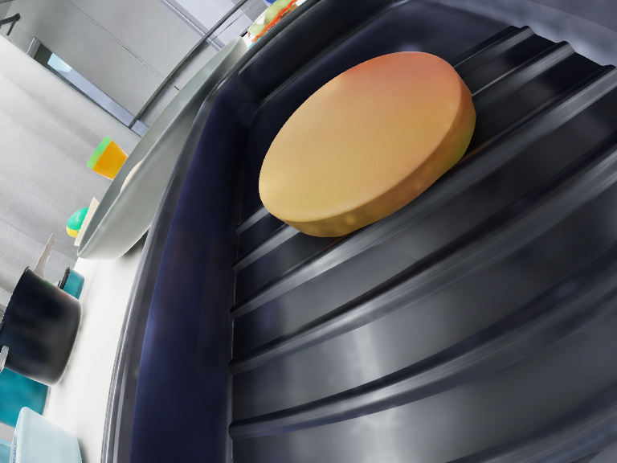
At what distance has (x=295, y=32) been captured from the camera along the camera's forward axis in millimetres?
153

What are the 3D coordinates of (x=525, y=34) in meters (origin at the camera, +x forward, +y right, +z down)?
(0.064, 0.064, -0.058)

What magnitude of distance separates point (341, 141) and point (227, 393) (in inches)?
2.81

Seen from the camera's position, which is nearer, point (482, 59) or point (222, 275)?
point (482, 59)

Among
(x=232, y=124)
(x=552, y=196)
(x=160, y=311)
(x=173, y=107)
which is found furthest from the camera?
(x=173, y=107)

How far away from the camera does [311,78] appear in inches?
5.90

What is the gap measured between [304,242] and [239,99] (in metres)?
0.128

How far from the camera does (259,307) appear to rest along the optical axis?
0.268 ft

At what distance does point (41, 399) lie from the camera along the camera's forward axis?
0.248 metres

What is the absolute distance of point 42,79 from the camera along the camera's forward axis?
1.163 m

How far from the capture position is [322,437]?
5.0cm

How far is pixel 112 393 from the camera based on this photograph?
0.053 metres

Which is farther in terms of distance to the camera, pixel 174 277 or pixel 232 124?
pixel 232 124

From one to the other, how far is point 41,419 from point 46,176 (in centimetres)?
144.7

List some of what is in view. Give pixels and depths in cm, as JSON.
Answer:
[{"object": "toy burger patty", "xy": [341, 143], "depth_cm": 7.9}, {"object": "black pot", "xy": [35, 315], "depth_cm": 21.1}, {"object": "toy burger lettuce", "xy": [271, 11], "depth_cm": 29.0}]

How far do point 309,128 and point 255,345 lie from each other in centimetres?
6.6

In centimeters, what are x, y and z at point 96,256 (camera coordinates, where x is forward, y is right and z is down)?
(19.9, -16.0, 1.9)

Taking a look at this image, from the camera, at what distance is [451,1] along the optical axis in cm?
10.1
